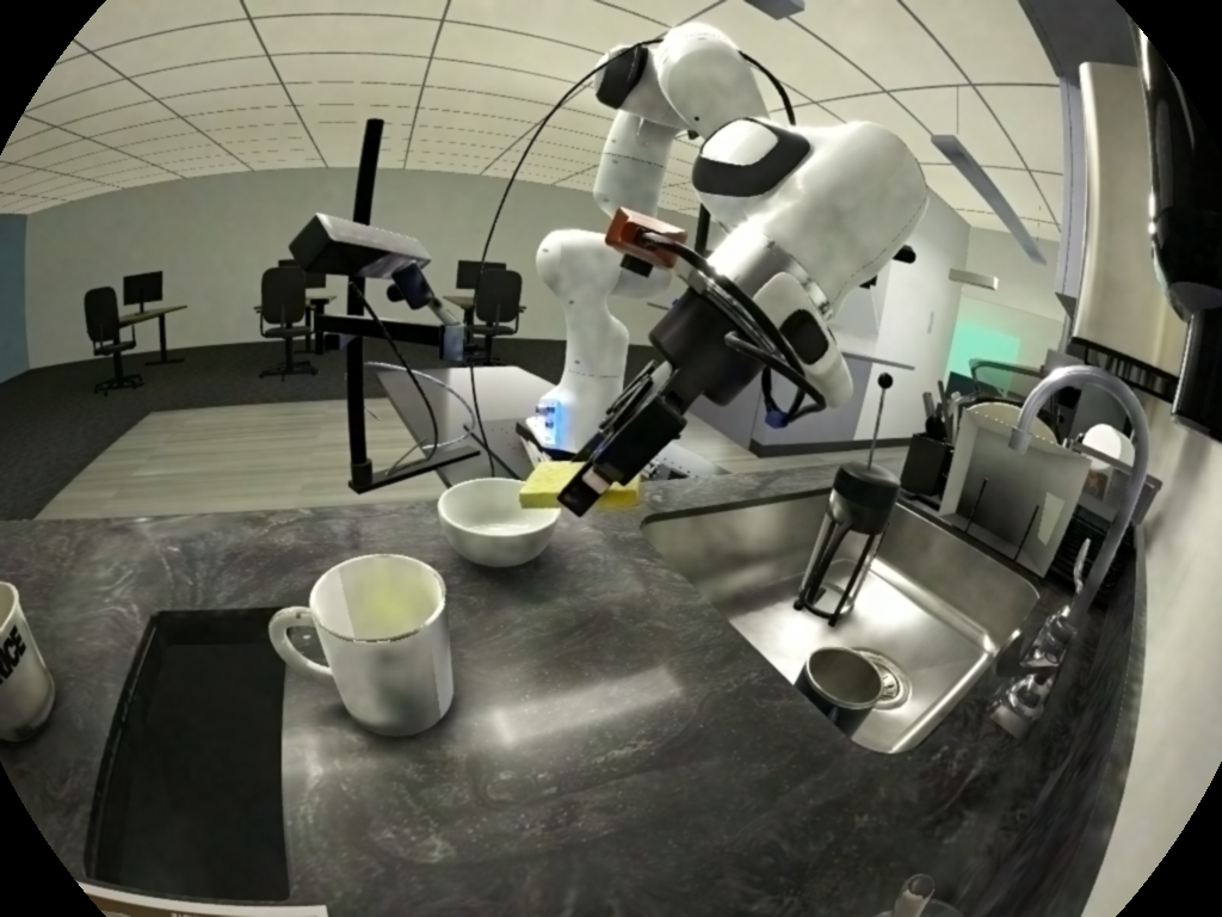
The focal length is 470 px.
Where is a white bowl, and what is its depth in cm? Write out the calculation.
Location: (513, 539)
Endpoints: (441, 522), (558, 522)
Size in the image = 558 - 441 = 117 px
True size ≈ 10.5 cm
Distance = focal length * true size / size in the image = 470 * 10.5 / 117 = 42.2 cm
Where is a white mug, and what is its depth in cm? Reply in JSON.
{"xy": [376, 650], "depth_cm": 20.2}
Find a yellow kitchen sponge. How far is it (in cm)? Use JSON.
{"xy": [554, 482], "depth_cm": 33.7}
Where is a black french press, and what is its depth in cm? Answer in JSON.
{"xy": [829, 573], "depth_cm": 60.7}
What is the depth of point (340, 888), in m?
0.133
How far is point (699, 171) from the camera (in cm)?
30.2
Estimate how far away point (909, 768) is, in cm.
23.5
